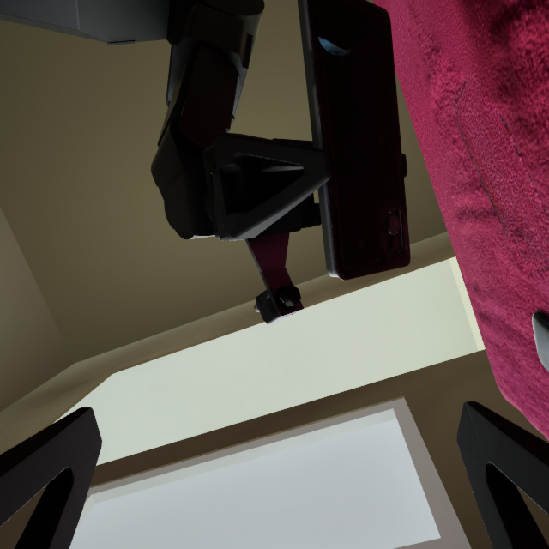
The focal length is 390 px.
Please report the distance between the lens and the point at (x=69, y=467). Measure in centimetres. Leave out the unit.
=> 9.4
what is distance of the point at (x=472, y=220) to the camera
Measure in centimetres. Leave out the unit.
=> 40.3
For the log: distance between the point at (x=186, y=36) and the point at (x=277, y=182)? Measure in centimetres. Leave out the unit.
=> 22.9
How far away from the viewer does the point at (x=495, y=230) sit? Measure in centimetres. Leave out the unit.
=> 36.2
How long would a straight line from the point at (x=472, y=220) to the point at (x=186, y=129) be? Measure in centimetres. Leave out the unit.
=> 29.8
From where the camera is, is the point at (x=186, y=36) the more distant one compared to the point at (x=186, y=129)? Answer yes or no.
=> yes
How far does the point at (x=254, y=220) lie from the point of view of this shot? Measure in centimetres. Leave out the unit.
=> 23.7
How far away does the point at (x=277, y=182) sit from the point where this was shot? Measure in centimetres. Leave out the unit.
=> 30.9
